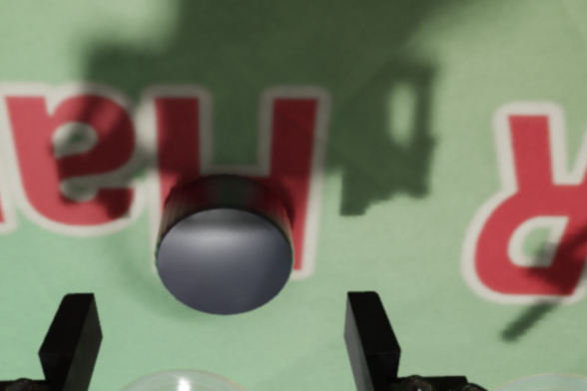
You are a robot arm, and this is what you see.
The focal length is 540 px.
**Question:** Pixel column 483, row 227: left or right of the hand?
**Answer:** right

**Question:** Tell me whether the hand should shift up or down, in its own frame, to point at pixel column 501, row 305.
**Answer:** down

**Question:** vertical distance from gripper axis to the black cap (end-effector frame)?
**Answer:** up: 0.2 inches

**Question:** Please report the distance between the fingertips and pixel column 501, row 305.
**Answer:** 4.2 inches

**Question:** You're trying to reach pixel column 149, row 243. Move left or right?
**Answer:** left

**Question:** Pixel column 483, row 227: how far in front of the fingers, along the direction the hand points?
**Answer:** 1.6 inches

